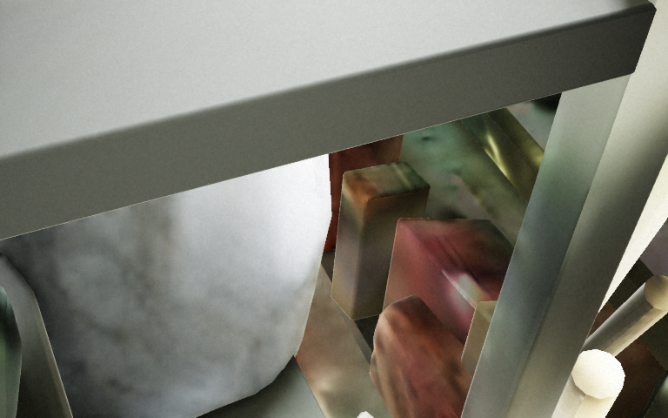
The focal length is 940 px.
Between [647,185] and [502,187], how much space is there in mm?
1295

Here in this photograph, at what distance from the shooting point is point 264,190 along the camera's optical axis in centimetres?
74.3

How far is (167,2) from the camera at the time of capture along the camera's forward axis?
27.6 centimetres

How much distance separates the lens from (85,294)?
672 millimetres

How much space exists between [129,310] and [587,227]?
40.5 centimetres

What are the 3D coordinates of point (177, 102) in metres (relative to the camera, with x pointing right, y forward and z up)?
(-0.041, 0.245, 0.028)

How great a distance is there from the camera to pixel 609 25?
290mm

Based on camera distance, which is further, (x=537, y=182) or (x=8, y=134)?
(x=537, y=182)

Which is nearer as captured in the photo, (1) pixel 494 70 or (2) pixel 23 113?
(2) pixel 23 113

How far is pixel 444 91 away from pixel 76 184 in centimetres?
10.8

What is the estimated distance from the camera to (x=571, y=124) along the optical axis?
0.349 meters

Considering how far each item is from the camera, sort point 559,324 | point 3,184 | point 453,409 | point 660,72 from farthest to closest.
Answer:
1. point 453,409
2. point 559,324
3. point 660,72
4. point 3,184

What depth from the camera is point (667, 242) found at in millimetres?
793

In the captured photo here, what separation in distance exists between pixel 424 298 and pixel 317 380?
401 millimetres

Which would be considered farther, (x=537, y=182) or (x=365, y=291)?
(x=365, y=291)

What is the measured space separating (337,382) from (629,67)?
1.304 meters

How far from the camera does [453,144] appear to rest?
5.640 ft

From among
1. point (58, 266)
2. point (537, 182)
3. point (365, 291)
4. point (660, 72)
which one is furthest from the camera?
point (365, 291)

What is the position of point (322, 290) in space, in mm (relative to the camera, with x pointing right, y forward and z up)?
(-21, 1706, -147)

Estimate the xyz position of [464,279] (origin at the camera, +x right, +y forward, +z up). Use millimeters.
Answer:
(161, 1160, -86)

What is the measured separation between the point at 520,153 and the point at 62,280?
0.416 meters

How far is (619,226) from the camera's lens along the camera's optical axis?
379 mm

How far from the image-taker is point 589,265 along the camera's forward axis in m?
0.390
